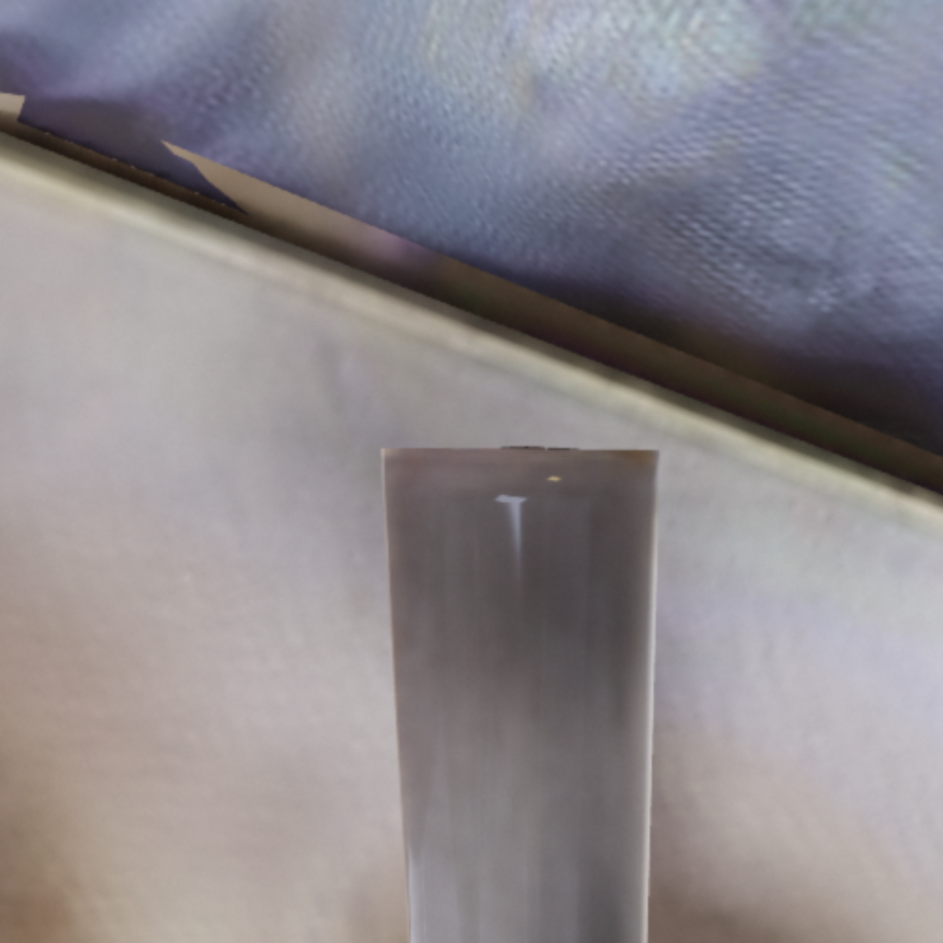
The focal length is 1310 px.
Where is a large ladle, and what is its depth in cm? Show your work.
Pixel: (568, 830)
Opposite edges: (405, 877), (647, 877)
Apparent size = 647 - 405 = 242 px
Actual size ≈ 3.4 cm
Distance from the camera = focal length · actual size / apparent size = 1310 · 3.4 / 242 = 18.4 cm
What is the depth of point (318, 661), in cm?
32.6
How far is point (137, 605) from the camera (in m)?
0.324
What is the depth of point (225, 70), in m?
0.321
